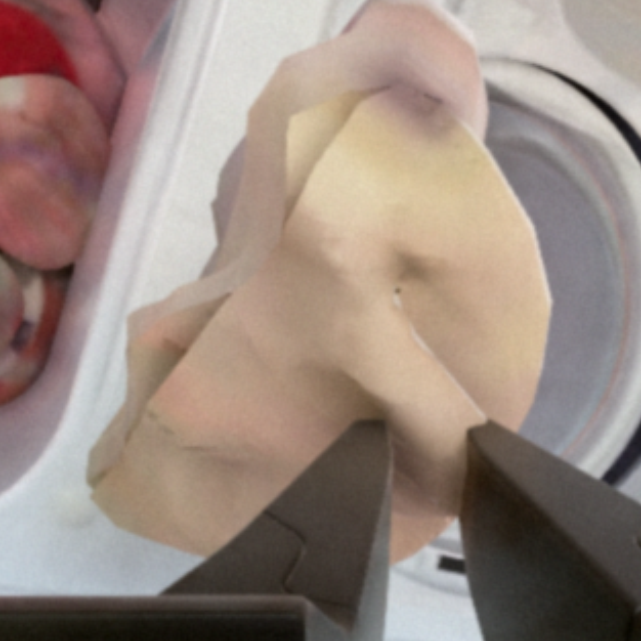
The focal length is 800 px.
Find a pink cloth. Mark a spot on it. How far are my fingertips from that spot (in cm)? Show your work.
Where the fingertips would meet: pixel (413, 457), depth ~ 10.7 cm
Pink cloth: pixel (13, 185), depth ~ 50.9 cm
Forward = object depth - fingertip depth = 50.9 - 10.7 = 40.2 cm
Right of the fingertips ~ -22.2 cm
Down from the fingertips ~ -15.4 cm
Straight-line distance = sqrt(forward**2 + right**2 + down**2) = sqrt(40.2**2 + (-22.2)**2 + (-15.4)**2) = 48.4 cm
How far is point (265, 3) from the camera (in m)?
0.258
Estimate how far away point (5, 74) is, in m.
0.531
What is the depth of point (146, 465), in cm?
15.7
